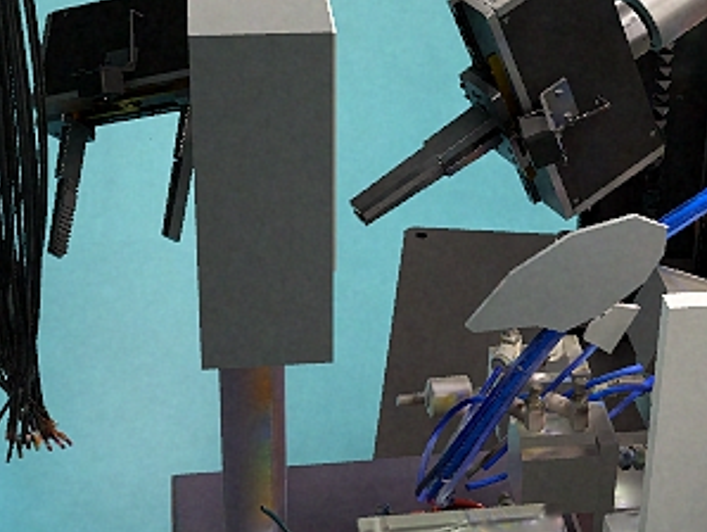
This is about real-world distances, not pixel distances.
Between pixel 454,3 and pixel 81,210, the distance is 1.72m.
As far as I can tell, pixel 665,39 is 1.05m from the camera.
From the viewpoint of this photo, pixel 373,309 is 2.43m away.
